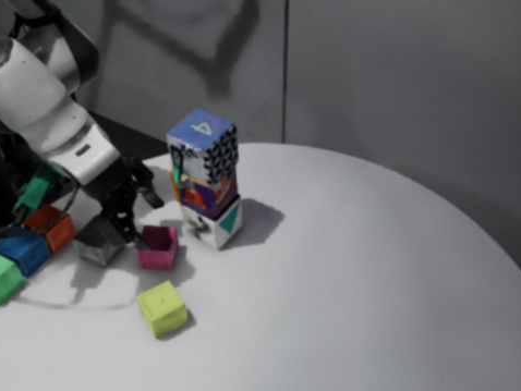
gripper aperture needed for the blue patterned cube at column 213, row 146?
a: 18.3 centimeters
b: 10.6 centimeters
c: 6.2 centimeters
b
